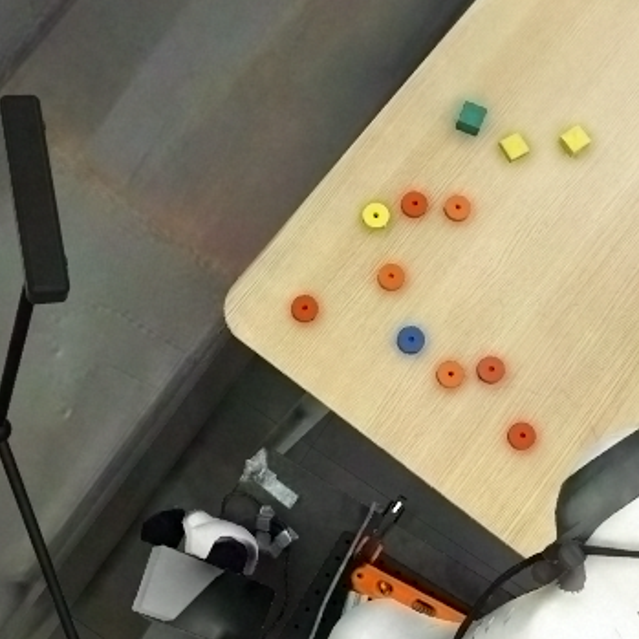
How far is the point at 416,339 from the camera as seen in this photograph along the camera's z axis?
1.446 metres

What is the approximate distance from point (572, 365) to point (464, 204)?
266 mm

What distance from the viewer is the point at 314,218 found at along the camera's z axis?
150.3 centimetres

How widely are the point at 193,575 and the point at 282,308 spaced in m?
0.379

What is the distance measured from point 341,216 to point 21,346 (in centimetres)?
57.8

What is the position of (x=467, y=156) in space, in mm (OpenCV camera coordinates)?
(208, -226, 1546)

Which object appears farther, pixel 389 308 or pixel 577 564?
pixel 389 308

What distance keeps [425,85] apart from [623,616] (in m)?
1.005

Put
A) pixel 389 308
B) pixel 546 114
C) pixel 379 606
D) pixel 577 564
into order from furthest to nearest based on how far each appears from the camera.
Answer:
pixel 546 114
pixel 389 308
pixel 379 606
pixel 577 564

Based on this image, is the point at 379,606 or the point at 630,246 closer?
the point at 379,606

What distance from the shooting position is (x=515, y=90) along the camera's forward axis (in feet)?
5.192

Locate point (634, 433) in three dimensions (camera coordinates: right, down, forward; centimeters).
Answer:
(21.9, 7.9, 74.9)

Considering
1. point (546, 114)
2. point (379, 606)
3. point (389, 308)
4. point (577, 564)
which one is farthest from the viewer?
point (546, 114)

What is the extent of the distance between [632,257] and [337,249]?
408mm

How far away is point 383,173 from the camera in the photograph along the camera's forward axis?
1.531 metres

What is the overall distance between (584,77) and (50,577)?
1013 mm

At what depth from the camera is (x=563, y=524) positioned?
757mm

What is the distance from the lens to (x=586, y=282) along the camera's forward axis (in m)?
1.497

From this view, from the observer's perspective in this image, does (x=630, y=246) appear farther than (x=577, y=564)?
Yes

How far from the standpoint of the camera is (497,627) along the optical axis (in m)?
0.776

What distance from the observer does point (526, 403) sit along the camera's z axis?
1438 mm

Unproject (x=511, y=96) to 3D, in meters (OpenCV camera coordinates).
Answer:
(0.273, -0.315, 1.580)

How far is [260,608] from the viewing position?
4.263ft
